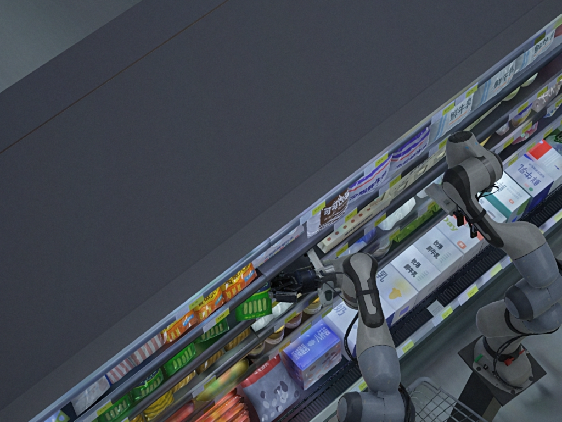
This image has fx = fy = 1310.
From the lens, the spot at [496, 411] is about 471 cm away.
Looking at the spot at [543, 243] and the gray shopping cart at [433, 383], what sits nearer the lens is the spot at [543, 243].
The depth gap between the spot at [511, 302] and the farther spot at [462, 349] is 64 cm.
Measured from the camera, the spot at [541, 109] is 450 cm away.
